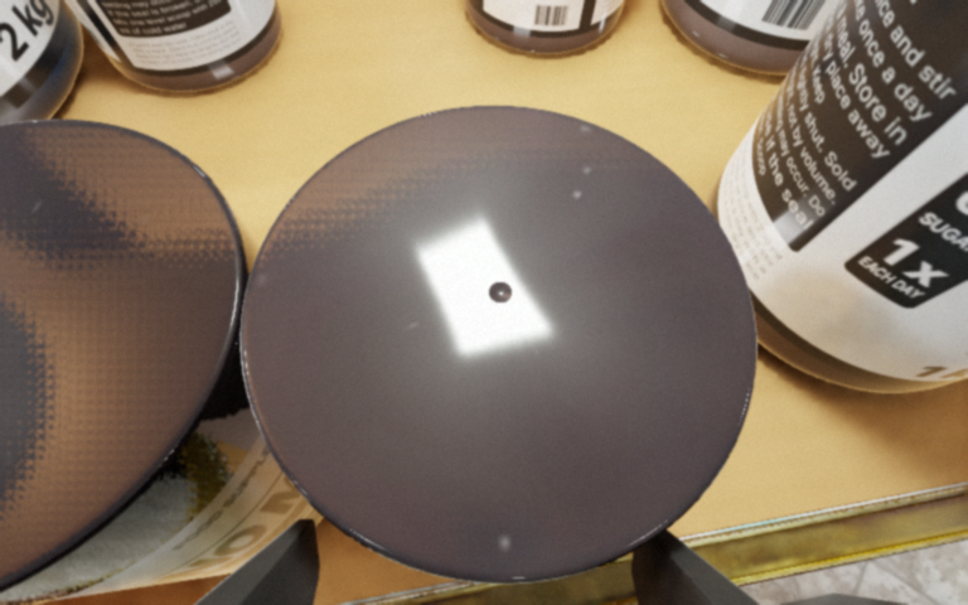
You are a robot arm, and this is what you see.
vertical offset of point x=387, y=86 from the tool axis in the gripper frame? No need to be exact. 9 centimeters up
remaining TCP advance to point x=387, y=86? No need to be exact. ~21 centimeters
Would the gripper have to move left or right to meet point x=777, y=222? right
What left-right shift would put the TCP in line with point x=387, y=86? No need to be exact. 5 centimeters left
